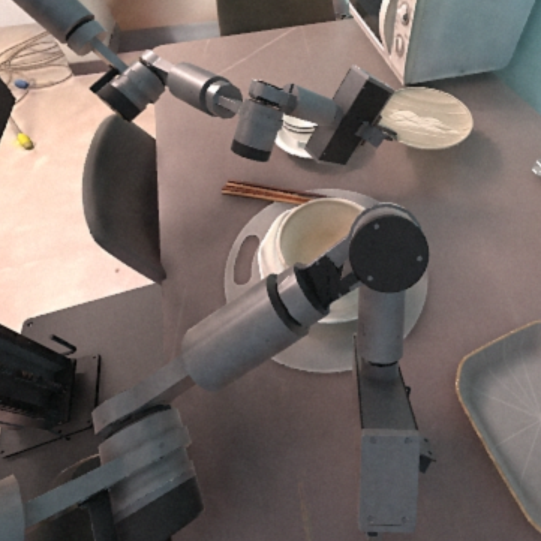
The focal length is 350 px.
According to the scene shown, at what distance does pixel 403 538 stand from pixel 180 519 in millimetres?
262

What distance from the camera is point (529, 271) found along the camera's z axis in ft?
1.747

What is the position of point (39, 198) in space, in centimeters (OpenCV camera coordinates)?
(-102.9, -37.9, 186.1)

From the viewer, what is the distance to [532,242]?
1.818 feet

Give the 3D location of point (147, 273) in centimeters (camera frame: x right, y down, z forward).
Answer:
(-17.9, -0.9, 62.0)

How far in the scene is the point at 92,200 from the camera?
23.79 inches

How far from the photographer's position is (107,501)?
0.341 meters

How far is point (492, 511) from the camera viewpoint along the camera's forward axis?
16.71 inches

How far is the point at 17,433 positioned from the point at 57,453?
10.5 centimetres

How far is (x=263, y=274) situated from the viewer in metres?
0.559

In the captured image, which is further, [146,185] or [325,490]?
[146,185]

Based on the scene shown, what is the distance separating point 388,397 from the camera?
0.309 m

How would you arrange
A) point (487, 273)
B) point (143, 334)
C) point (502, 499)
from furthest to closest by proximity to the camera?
point (143, 334) → point (487, 273) → point (502, 499)

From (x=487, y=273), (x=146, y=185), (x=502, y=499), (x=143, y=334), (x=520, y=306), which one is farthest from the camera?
(x=143, y=334)

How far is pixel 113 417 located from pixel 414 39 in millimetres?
840

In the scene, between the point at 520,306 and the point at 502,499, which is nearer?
the point at 502,499

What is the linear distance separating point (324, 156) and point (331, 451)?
1.360 feet

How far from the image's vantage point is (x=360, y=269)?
23.4cm

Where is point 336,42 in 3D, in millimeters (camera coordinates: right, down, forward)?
(204, -703, 944)

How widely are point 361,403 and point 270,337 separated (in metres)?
0.094

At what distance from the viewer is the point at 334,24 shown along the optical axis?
99.9 cm

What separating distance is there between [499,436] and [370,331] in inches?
11.17

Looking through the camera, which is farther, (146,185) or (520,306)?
(146,185)
